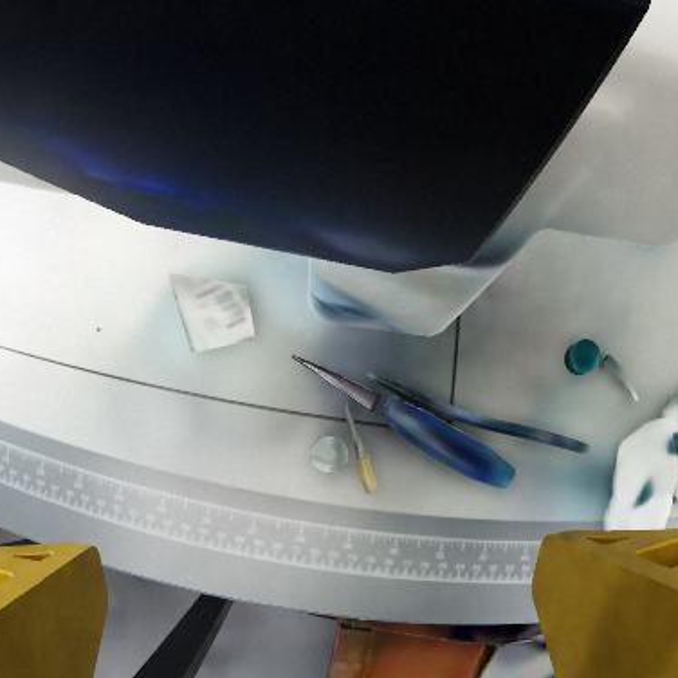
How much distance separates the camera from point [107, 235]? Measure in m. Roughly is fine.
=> 0.30 m
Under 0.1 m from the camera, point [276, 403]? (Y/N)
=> N
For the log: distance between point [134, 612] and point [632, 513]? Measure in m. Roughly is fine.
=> 0.93 m
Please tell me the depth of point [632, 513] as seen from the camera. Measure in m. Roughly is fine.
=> 0.27 m
